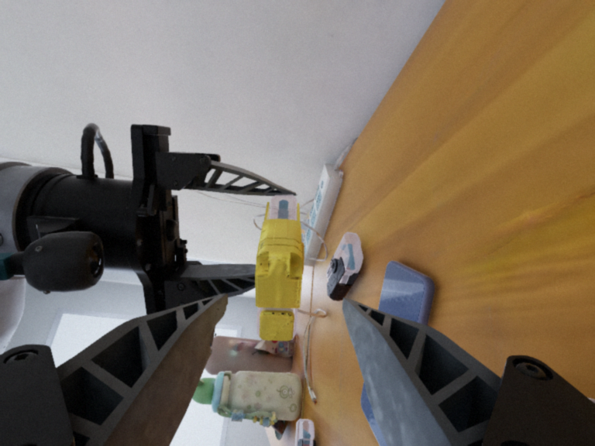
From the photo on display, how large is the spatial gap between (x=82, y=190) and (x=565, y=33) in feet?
0.962

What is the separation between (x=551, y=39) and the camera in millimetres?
168

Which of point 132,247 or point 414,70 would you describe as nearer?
point 132,247

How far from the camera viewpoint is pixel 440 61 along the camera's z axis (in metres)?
0.278

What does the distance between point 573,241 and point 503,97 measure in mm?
108

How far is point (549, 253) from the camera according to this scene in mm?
150

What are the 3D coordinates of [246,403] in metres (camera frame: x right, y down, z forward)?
(-0.093, 0.332, 0.543)

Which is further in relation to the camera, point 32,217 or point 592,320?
point 32,217

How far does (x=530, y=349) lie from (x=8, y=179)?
0.312 m

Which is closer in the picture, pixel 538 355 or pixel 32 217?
pixel 538 355

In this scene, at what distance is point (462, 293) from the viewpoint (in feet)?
0.673

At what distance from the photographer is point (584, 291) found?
132 mm

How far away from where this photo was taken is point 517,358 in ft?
0.189

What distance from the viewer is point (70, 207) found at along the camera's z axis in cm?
18.0

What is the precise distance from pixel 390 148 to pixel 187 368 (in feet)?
1.109

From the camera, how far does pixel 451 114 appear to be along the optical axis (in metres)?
0.249

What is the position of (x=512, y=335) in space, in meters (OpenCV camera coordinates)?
(0.119, 0.062, 0.163)
